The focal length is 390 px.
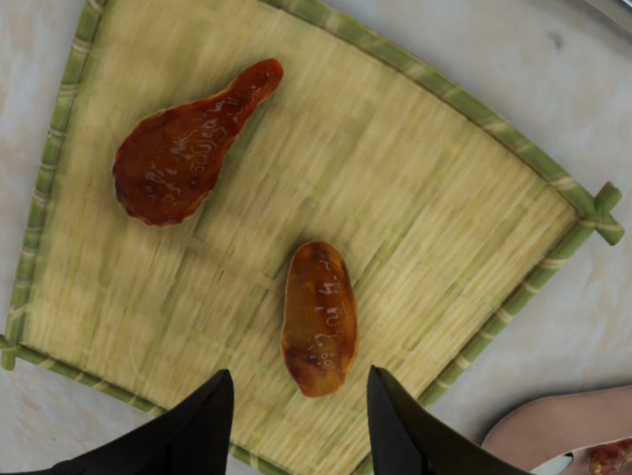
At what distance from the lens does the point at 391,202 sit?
14.6 centimetres

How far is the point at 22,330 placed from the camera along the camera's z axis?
6.29 inches

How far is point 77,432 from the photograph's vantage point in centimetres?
22.0

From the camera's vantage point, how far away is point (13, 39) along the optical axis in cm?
13.2

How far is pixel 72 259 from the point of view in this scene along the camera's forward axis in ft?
0.52

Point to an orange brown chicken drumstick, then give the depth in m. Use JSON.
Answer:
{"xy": [176, 159], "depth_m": 0.122}

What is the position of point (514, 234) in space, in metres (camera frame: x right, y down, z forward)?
(0.077, -0.001, 0.139)

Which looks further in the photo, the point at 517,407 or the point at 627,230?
the point at 517,407

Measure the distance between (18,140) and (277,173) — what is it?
134 millimetres

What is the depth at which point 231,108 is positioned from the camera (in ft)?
0.40

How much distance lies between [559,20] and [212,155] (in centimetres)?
14.9

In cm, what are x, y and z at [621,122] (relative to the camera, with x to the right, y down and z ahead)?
(13.9, -5.3, 13.4)

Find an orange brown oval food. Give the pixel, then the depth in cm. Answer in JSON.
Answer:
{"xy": [308, 305], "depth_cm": 14.3}

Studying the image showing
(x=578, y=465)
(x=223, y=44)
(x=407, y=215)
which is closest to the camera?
(x=223, y=44)

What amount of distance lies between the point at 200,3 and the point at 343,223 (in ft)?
0.32

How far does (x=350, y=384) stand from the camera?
17.6 cm

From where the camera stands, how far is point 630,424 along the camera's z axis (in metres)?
0.15

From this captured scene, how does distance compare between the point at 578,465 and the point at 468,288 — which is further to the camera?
the point at 578,465

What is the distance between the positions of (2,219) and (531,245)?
0.26 metres
